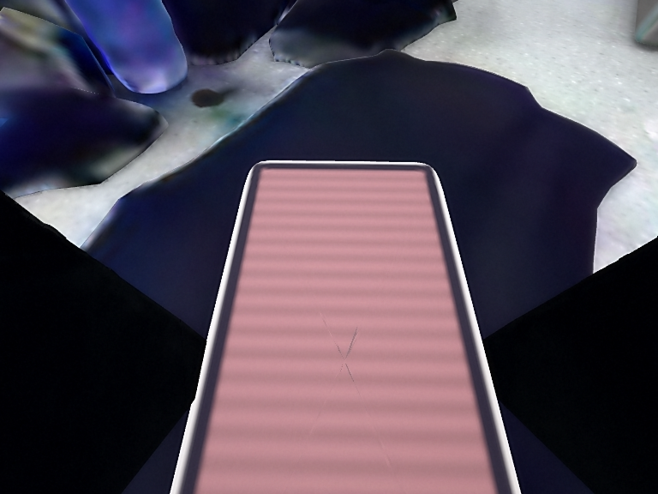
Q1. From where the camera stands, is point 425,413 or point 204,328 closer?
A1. point 425,413

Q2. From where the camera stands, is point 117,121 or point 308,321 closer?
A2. point 308,321

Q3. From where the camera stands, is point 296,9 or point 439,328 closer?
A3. point 439,328

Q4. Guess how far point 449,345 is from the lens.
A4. 8.1 centimeters

